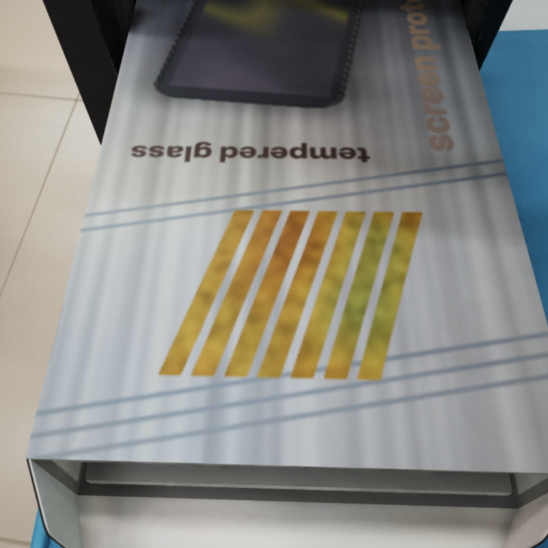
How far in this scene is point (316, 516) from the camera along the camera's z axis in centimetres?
10.1

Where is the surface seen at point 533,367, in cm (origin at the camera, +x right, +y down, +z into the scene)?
(4.1, 1.5, 9.0)

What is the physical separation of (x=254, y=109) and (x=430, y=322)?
6.0cm

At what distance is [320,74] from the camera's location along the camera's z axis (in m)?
0.13

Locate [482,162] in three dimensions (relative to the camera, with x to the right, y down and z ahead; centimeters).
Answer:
(4.1, -2.2, 11.5)

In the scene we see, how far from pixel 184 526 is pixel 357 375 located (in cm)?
4.2

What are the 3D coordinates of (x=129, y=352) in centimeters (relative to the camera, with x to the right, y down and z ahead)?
(-2.3, 1.3, 9.1)

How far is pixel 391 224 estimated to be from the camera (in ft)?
0.35

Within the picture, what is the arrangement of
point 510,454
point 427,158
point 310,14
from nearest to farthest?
1. point 510,454
2. point 427,158
3. point 310,14

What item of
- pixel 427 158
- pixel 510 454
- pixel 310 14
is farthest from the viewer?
pixel 310 14

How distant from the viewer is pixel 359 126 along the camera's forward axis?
120 mm

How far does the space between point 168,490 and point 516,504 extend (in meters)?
0.06

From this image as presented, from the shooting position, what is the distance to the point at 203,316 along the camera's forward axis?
0.10 meters

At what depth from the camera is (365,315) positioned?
9.5cm

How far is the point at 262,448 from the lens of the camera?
8.3 centimetres

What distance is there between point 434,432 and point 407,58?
3.45 inches

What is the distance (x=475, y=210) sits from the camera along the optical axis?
0.354ft

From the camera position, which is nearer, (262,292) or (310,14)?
(262,292)

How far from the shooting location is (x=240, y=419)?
85 millimetres

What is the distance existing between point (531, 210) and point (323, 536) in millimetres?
137

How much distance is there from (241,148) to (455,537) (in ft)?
0.27

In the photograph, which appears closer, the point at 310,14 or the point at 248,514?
the point at 248,514

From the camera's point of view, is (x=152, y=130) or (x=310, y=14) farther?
(x=310, y=14)
